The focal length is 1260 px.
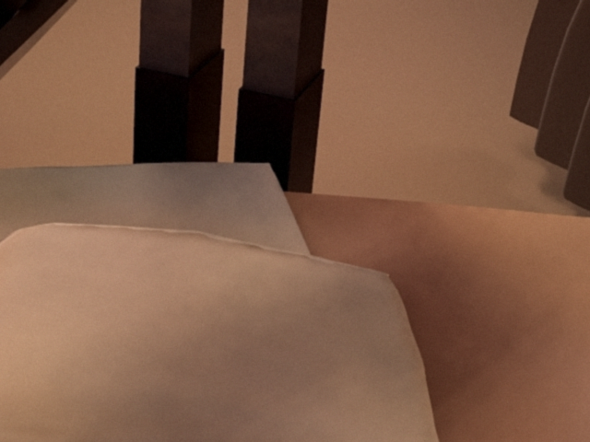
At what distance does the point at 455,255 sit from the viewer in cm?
85.8

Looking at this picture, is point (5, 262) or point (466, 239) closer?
point (5, 262)

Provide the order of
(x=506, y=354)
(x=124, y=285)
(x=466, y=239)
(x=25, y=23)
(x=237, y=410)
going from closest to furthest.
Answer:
(x=25, y=23), (x=237, y=410), (x=124, y=285), (x=506, y=354), (x=466, y=239)

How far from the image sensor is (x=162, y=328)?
66.6 centimetres

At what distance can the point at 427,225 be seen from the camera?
89.3 centimetres

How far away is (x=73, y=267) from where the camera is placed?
719 mm

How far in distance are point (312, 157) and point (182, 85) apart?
0.470 feet

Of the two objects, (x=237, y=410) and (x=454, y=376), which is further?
(x=454, y=376)

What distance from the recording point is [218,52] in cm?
111.4

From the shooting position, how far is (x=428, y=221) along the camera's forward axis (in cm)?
89.9

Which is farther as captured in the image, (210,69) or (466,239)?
(210,69)

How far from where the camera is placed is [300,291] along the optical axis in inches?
28.71

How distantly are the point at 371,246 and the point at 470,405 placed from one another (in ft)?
0.588

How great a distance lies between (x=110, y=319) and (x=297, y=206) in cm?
26.1

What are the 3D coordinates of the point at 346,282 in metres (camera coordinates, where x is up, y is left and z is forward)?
(-0.037, -0.031, 0.758)

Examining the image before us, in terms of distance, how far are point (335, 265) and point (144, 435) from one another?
0.225 meters

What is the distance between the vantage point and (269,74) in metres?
1.031

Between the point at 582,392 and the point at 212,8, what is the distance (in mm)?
505

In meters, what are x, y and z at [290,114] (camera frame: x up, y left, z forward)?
(0.088, 0.003, 1.039)

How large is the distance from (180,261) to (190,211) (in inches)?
4.35

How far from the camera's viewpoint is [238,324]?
68.1 cm

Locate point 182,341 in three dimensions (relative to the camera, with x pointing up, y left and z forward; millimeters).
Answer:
(-63, 59, 658)

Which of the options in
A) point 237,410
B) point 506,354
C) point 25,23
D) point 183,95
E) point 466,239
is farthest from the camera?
point 183,95
